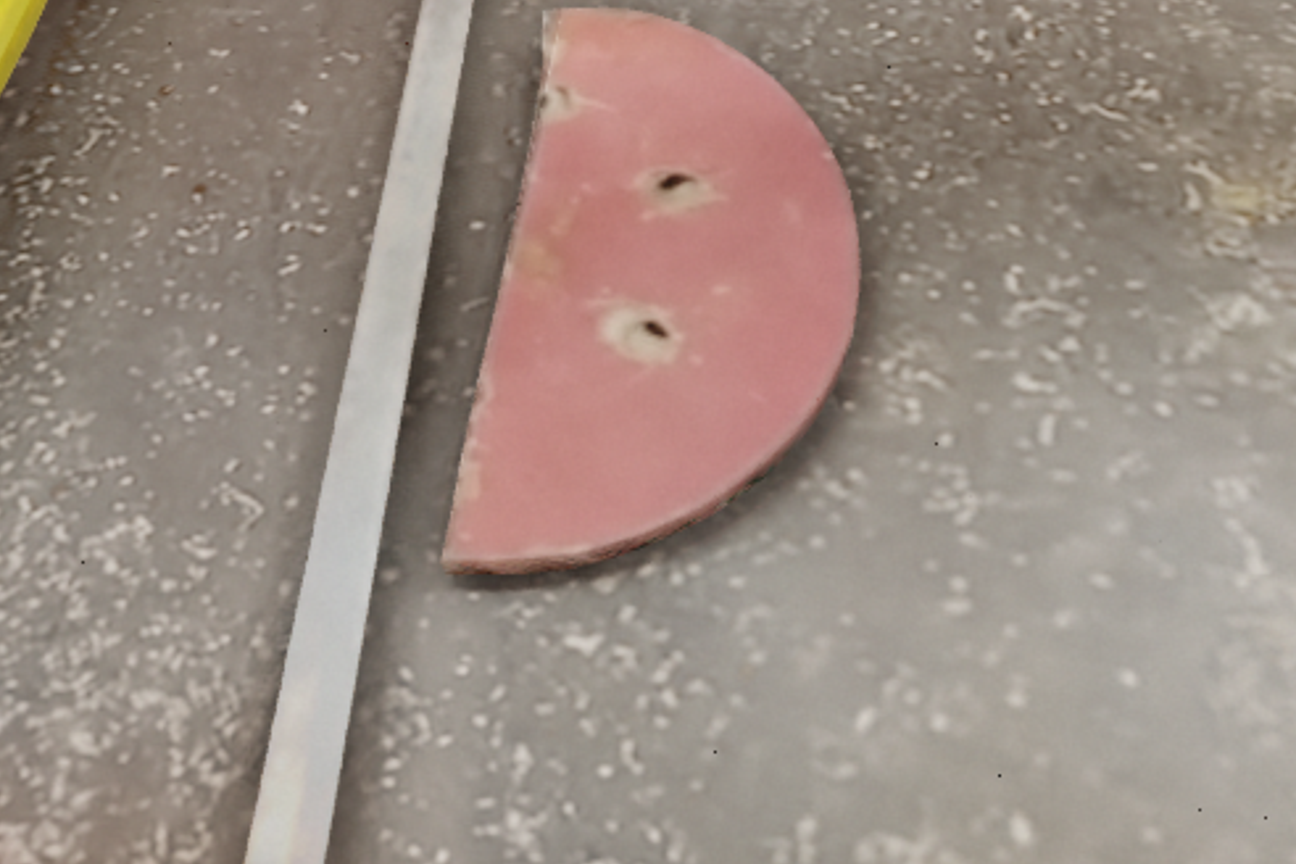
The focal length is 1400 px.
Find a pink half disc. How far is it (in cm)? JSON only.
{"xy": [683, 222], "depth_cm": 29.6}
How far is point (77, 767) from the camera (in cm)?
23.9
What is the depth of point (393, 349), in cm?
28.0
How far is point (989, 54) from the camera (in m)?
0.331
